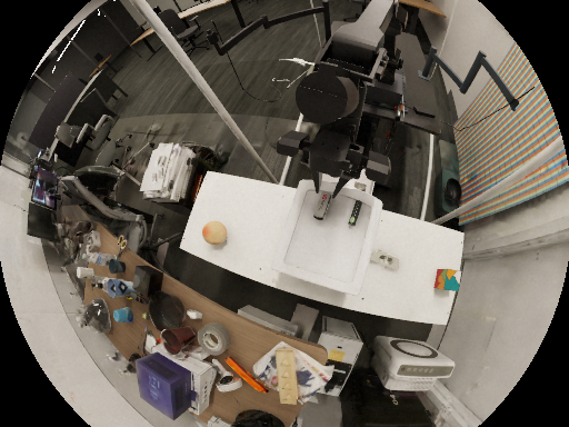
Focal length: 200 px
Estimate depth: the surface at (495,290). Measure in cm. Leave out the unit.
61.5

How far away from the viewer does the air purifier at pixel (403,368) sit in cm? Leave out the unit.
61.5

whats closer to the camera the surface at (322,334) or the purple box at pixel (176,385)
purple box at pixel (176,385)

Estimate how far the surface at (246,33) lies from the purple box at pixel (176,385) in the physical scene. Measure in cm. Leave out the unit.
119.2

Tell me the distance from the viewpoint to the surface at (246,33). Measure in cm. Leave out the unit.
52.3

Tell me by how much the surface at (406,186) is farther from the camera than the surface at (279,208). Measure in cm. Leave out the unit.
69.9

How much is the distance from the air purifier at pixel (403,368) to the surface at (411,171) in cm? Leave out the unit.
133.3

